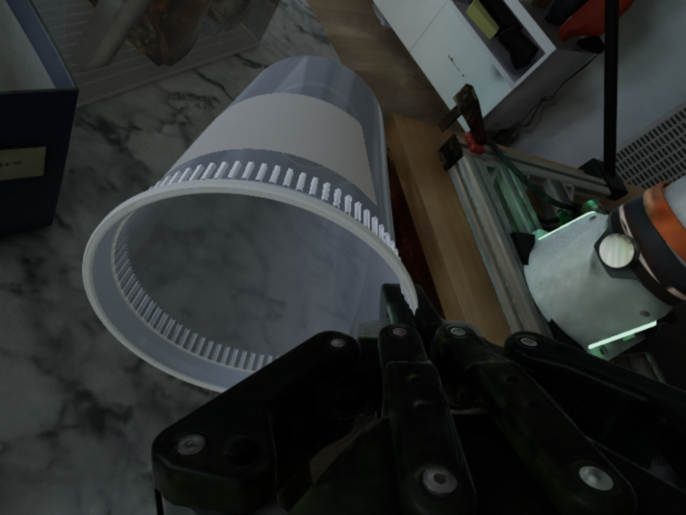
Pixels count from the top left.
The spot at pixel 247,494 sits 7.5 cm from the camera.
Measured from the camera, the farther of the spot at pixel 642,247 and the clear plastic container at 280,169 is the spot at pixel 642,247.
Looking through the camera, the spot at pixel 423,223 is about 57.4 cm away.
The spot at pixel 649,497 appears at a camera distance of 7.6 cm.
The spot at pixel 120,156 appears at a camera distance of 34.5 cm.
